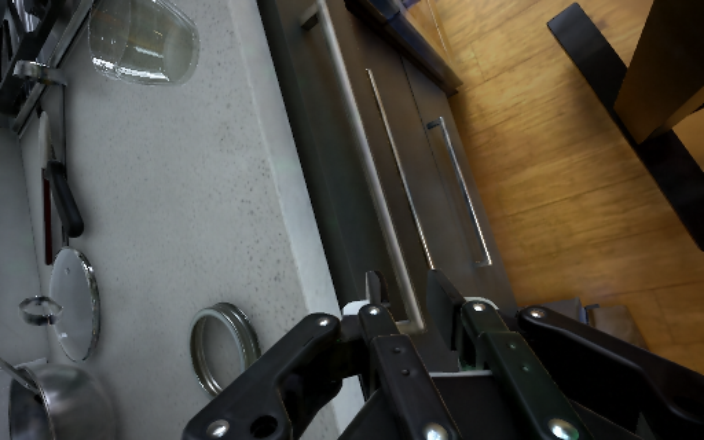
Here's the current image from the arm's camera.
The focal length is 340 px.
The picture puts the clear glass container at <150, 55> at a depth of twenty-eight centimetres.
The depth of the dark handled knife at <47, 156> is fifty-two centimetres.
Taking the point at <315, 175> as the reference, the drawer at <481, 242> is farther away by thirty-nine centimetres.
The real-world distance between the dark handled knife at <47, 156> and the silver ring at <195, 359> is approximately forty-four centimetres.
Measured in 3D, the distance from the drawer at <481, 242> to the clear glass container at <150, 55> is sixty-three centimetres.
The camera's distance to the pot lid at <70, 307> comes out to forty-seven centimetres.
